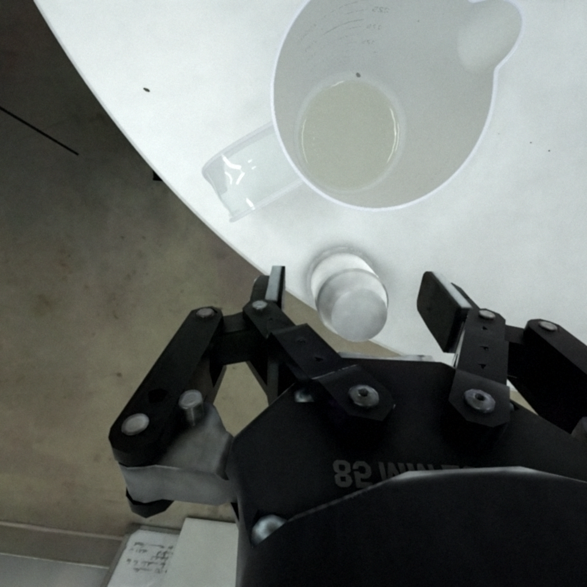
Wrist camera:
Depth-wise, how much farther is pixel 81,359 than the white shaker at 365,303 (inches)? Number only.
34.9

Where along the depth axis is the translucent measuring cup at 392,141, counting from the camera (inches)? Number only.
8.1

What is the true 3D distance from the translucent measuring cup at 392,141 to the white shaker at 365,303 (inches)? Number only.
4.3

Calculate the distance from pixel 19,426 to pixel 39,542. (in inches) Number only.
16.8

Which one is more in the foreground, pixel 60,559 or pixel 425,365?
pixel 425,365

